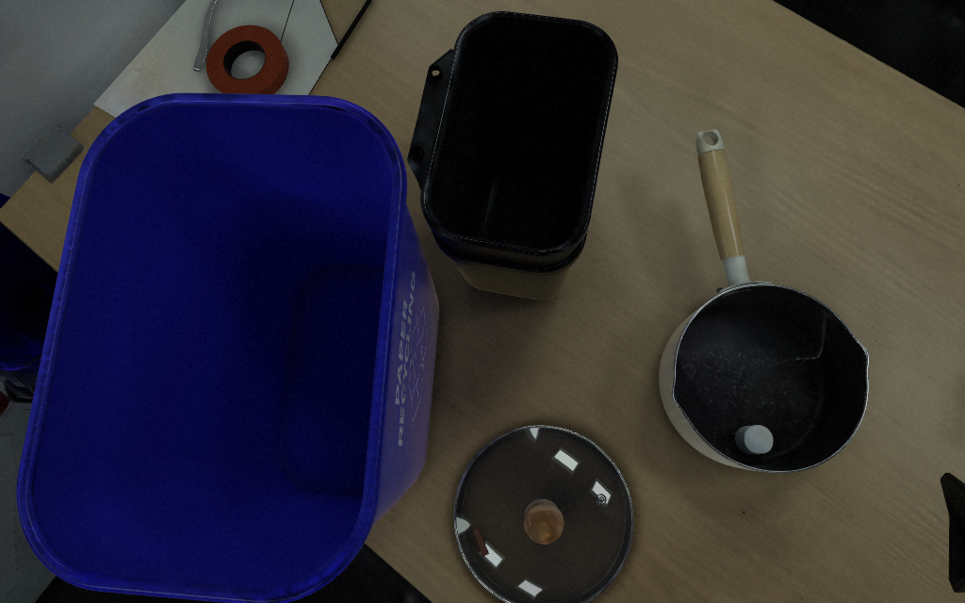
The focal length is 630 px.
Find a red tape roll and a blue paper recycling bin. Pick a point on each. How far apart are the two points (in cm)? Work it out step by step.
Red tape roll: pixel (280, 64), depth ≈ 72.1 cm
Blue paper recycling bin: pixel (278, 386), depth ≈ 64.3 cm
Gap across the image ≈ 35.6 cm
Depth gap = 72.1 − 64.3 = 7.8 cm
Distance = √(gap across the image² + depth gap²) = √(35.6² + 7.8²) = 36.4 cm
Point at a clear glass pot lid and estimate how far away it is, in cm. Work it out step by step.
Location: (548, 497)
Edges: (453, 513), (633, 513)
Size in the image = 633 − 453 = 180 px
Physical size ≈ 17.0 cm
Distance from the camera = focal length × physical size ÷ size in the image = 630 × 17.0 ÷ 180 = 59.5 cm
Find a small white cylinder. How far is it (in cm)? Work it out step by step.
Location: (758, 436)
Edges: (735, 439), (772, 439)
Size in the image = 772 − 735 = 37 px
Physical size ≈ 3.4 cm
Distance from the camera = focal length × physical size ÷ size in the image = 630 × 3.4 ÷ 37 = 57.9 cm
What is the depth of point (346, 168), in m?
0.461
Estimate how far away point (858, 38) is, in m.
1.495
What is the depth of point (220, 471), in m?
0.535
